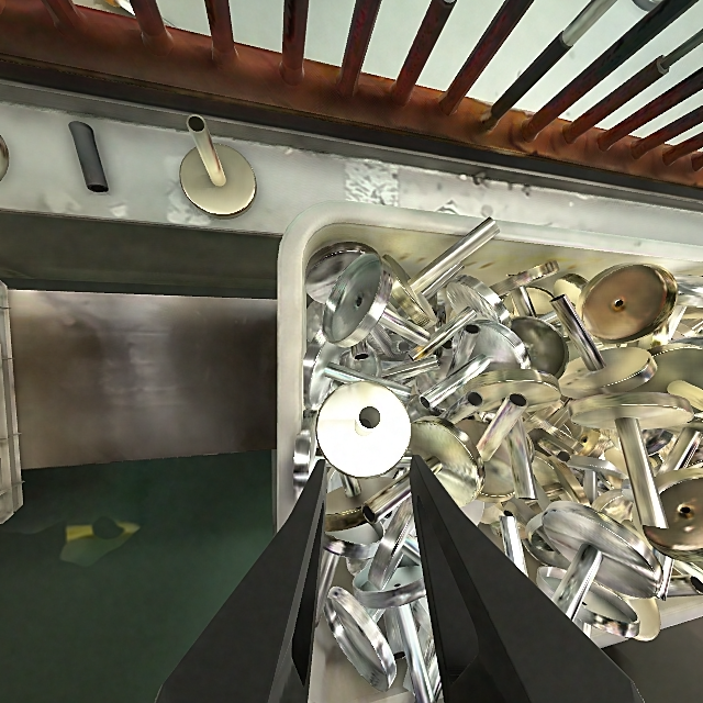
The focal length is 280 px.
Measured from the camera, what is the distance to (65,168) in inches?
9.29

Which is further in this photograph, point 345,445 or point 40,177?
point 40,177

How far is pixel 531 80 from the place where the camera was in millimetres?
239

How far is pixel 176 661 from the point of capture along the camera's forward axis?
3.379ft

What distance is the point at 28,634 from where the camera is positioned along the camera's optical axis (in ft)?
3.030

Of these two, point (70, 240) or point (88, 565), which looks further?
point (88, 565)

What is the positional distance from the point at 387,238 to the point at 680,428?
0.313 m

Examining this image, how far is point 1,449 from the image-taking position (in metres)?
0.353

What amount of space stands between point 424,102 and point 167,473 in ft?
4.042

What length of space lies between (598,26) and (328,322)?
538mm

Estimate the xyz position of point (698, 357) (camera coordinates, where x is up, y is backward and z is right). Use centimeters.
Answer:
(-0.4, -20.4, 25.1)

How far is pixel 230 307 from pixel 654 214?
0.619 meters

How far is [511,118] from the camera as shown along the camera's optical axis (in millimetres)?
300

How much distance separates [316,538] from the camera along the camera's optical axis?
10.4 centimetres

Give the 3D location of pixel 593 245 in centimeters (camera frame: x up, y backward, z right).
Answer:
(8.4, -22.3, 19.1)

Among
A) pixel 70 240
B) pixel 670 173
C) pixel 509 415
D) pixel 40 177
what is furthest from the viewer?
pixel 670 173

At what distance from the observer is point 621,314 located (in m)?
0.234

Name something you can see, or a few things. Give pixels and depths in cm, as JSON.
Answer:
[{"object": "peg rack", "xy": [247, 73], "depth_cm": 23.9}]
